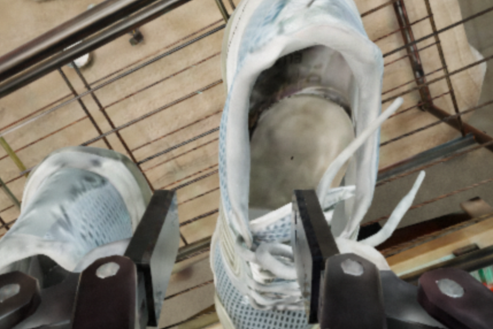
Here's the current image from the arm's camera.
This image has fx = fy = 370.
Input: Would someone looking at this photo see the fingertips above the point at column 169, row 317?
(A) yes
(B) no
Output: (A) yes
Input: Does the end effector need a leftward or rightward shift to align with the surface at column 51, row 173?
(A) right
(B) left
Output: (B) left
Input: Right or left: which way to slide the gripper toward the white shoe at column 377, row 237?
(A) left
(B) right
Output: (B) right
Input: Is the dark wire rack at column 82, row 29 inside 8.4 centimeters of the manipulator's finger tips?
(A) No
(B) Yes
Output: (A) No
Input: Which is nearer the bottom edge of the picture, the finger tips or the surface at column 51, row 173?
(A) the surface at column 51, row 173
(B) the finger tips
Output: (B) the finger tips
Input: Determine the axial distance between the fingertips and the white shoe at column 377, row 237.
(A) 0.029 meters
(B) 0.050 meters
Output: (A) 0.029 meters
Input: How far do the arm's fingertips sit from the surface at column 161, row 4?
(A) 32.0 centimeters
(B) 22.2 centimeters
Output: (A) 32.0 centimeters
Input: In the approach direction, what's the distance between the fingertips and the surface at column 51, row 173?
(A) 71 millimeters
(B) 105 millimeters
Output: (B) 105 millimeters
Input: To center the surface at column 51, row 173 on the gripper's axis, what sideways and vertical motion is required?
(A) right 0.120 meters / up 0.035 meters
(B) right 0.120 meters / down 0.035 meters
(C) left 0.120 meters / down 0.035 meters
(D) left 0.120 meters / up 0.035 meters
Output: (C) left 0.120 meters / down 0.035 meters
